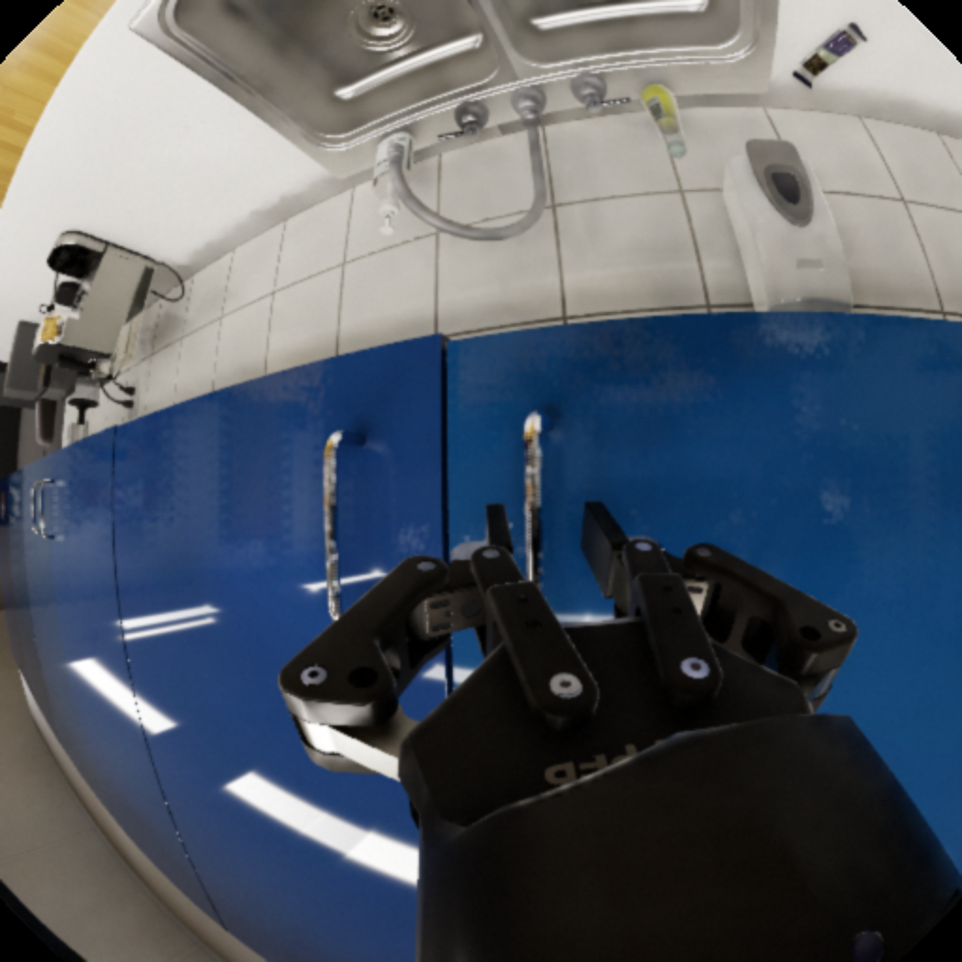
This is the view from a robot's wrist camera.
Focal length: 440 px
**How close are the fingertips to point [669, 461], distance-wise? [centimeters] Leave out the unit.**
6.6

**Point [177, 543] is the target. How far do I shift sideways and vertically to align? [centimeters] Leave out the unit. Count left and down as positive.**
+29.3, +8.9

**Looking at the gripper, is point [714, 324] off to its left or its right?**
right

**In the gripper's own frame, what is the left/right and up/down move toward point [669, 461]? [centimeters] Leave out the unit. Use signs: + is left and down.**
-6.0, -2.1

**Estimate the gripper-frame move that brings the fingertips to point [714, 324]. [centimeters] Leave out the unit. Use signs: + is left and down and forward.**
-8.5, -8.4, +3.2

